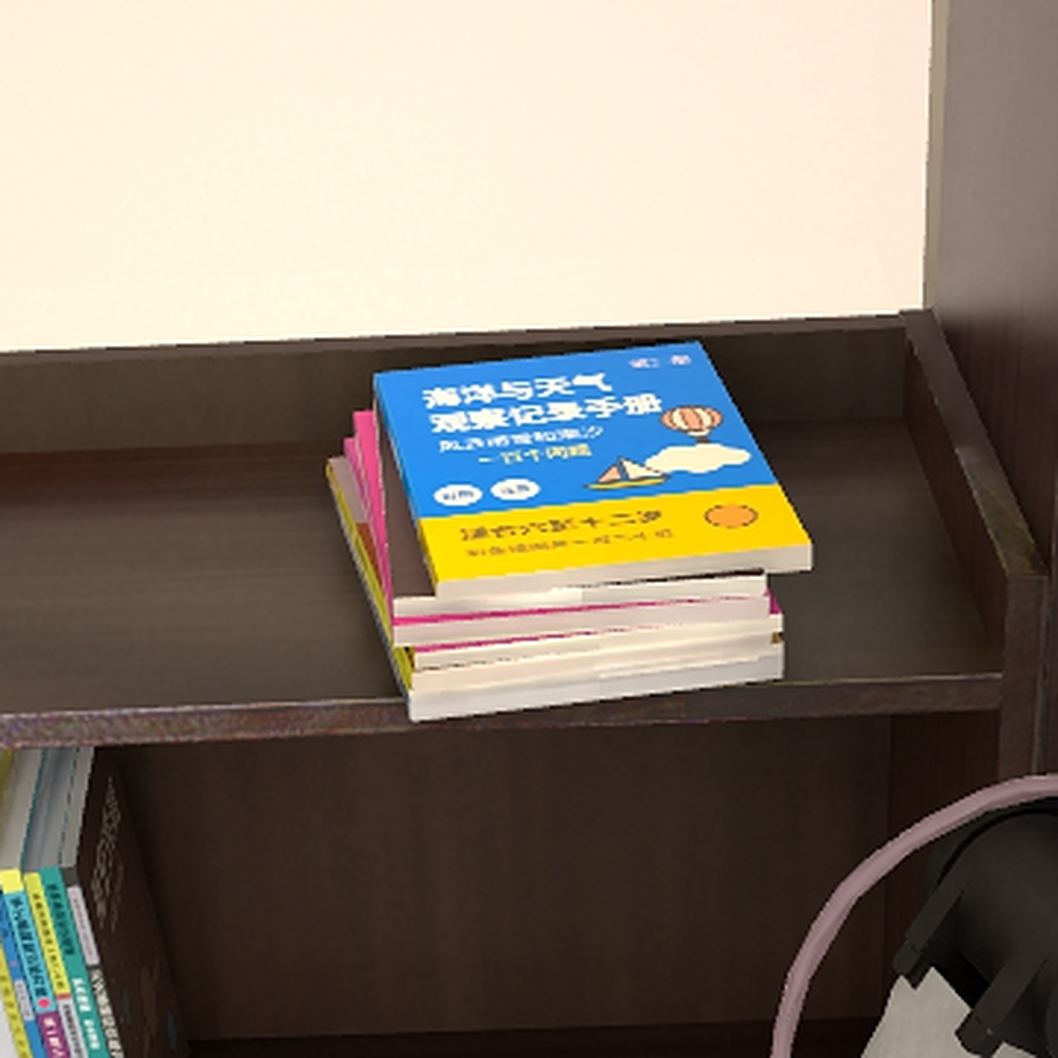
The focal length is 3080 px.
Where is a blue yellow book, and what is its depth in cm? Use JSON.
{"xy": [656, 474], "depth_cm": 141.4}
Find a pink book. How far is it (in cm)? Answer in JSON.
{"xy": [683, 615], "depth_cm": 134.3}
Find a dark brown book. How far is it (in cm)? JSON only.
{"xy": [107, 877], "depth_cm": 162.6}
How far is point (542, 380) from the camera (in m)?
1.519
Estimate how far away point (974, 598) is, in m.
1.426
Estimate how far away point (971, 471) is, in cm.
143.8
